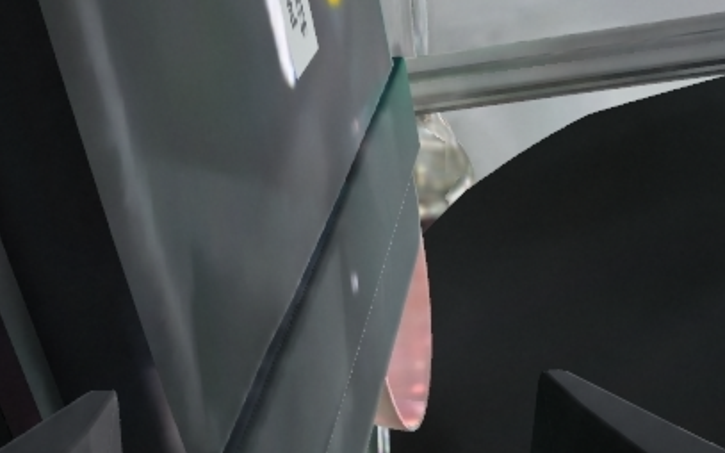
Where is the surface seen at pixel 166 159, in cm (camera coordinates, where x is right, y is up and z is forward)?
(-3.0, 1.0, 17.7)

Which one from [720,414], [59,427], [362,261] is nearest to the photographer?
[59,427]

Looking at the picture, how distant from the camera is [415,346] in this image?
2.178 feet

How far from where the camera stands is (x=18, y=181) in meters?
0.156

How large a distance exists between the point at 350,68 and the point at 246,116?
8.4cm

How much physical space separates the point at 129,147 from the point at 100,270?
0.058 feet

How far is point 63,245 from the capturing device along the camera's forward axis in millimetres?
160

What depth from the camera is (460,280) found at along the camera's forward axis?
0.843 meters

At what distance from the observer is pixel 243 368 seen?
0.198m

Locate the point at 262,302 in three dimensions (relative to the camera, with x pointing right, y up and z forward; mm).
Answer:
(-18, -14, 212)

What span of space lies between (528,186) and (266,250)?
2.098 ft

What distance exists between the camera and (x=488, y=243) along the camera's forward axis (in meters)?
0.843

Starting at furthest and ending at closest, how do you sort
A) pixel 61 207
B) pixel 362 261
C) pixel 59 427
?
pixel 362 261
pixel 61 207
pixel 59 427

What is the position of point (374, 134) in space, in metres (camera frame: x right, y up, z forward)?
(0.003, 0.024, 0.305)

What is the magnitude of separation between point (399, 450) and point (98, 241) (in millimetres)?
675

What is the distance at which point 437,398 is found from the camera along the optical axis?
81.8cm

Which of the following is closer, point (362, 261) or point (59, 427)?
point (59, 427)

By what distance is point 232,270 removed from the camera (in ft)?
0.653

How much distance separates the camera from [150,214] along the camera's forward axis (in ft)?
0.554

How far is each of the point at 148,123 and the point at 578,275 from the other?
2.205ft

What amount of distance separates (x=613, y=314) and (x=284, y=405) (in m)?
0.620

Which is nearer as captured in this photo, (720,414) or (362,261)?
(362,261)

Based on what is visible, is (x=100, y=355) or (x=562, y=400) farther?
(x=100, y=355)
